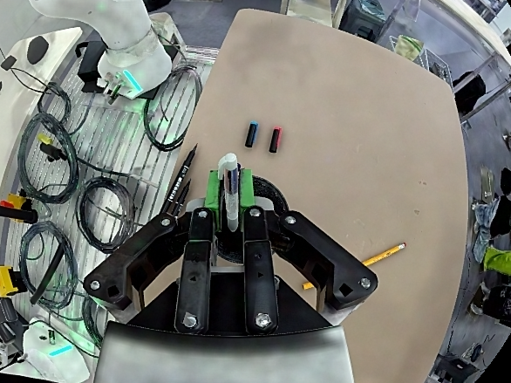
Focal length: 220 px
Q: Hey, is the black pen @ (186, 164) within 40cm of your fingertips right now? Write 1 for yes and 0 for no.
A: 1
